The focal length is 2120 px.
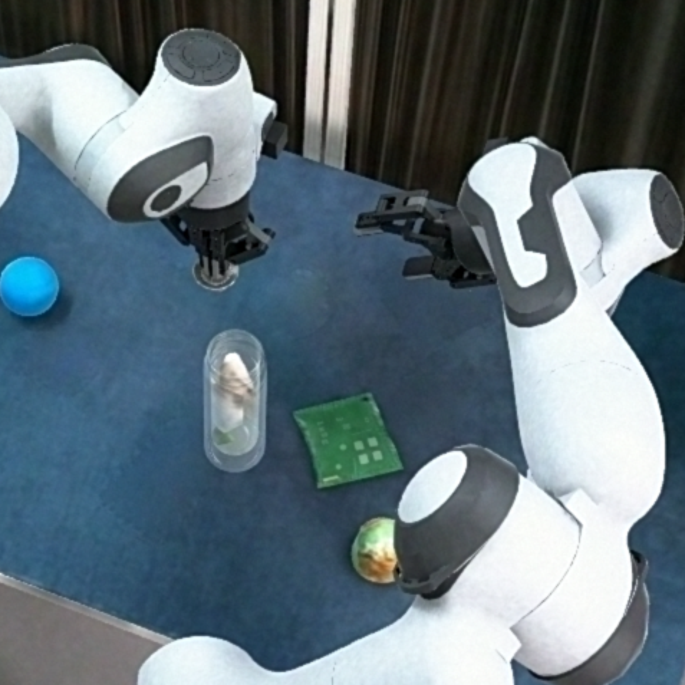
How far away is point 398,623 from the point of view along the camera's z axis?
1.57 meters

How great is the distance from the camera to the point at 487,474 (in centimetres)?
152.9

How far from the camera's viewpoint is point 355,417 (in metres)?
2.25

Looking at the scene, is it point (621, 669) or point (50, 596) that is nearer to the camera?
point (621, 669)

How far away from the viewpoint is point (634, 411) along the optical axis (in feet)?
5.25

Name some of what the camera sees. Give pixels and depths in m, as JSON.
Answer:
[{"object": "clear bottle", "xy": [223, 404], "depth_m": 2.088}, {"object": "blue ball", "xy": [26, 297], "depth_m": 2.251}]

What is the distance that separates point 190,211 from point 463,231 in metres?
0.26

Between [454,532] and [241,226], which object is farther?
[241,226]

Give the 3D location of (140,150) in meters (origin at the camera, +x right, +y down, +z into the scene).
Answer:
(-0.173, -0.165, 1.815)

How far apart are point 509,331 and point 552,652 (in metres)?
0.28

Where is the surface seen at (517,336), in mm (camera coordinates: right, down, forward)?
(140, -5, 1700)

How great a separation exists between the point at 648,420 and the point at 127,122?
52.9 cm

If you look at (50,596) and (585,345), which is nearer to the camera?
(585,345)

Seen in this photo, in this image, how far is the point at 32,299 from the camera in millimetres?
2253

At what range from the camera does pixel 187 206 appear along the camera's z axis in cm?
194.3

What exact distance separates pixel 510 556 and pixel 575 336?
22.4cm

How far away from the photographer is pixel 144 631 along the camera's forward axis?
2136 millimetres

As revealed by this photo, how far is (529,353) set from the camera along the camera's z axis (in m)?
1.69
